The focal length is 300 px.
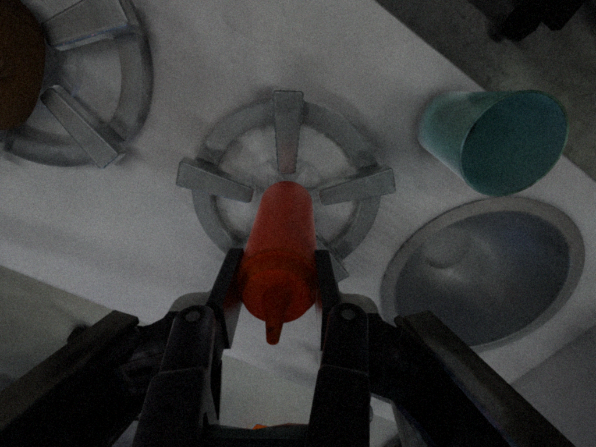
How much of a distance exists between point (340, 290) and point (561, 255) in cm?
18.4

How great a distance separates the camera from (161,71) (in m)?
0.180

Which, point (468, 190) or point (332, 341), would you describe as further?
point (468, 190)

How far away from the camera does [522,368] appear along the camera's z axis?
0.991 ft

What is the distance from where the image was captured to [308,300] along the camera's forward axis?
0.379ft

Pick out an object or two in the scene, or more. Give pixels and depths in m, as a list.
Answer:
- grey sink bowl [495, 286]: 0.302 m
- teal container [509, 152]: 0.162 m

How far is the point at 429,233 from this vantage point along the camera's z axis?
227 millimetres

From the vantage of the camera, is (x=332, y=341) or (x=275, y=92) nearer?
(x=332, y=341)

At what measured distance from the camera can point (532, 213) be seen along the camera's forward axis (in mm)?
220

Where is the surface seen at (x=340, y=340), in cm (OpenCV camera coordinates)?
(1.2, 3.2, 8.0)

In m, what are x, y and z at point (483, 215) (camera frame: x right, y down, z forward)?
(0.172, -0.008, 0.275)

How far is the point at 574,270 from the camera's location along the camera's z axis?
9.57 inches

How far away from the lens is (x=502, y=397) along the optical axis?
65 mm

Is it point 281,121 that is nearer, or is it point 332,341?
point 332,341

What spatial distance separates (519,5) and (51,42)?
0.692 metres

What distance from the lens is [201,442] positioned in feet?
0.205

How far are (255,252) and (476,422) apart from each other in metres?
0.082

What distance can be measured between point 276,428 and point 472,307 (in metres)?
0.308
